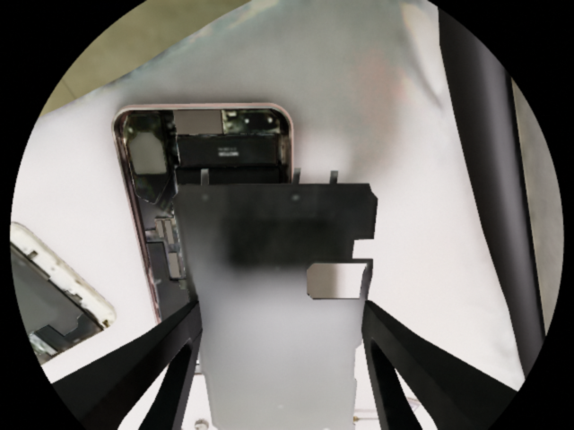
Query: What is the distance between the camera and the dark grey shield plate at <264, 346>?
Options: 136 millimeters | 63 millimeters
Result: 136 millimeters
Query: Which sits further from the lens, pixel <159, 202> or pixel <235, 313>?
Options: pixel <159, 202> | pixel <235, 313>
Result: pixel <159, 202>
Query: Give the 3D distance separating pixel <256, 257> and the dark grey shield plate at <264, 346>.
Options: 21 millimeters | 43 millimeters | 89 millimeters | 10 millimeters
Result: 43 millimeters
